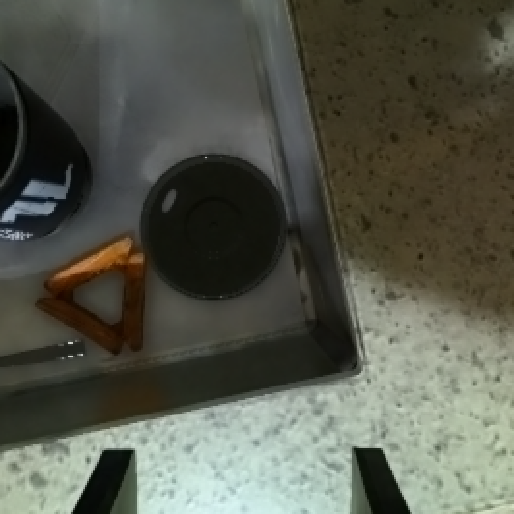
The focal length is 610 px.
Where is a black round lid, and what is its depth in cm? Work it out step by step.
Pixel: (248, 223)
Edges: (139, 228), (287, 228)
Span in pixels = 287 - 139 = 148 px
Actual span: about 11.1 cm
Depth = focal length * actual span / span in pixels = 610 * 11.1 / 148 = 45.8 cm
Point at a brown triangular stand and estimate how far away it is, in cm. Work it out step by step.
Pixel: (126, 261)
Edges: (81, 334), (133, 248)
Span in pixels = sqrt((133 - 81)^2 + (334 - 248)^2) = 100 px
Actual span: about 7.4 cm
Depth = focal length * actual span / span in pixels = 610 * 7.4 / 100 = 45.1 cm
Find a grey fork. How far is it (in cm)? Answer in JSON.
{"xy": [28, 356], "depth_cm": 45.9}
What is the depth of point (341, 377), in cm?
32.4
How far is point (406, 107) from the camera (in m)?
0.333
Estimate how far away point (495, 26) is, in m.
0.339
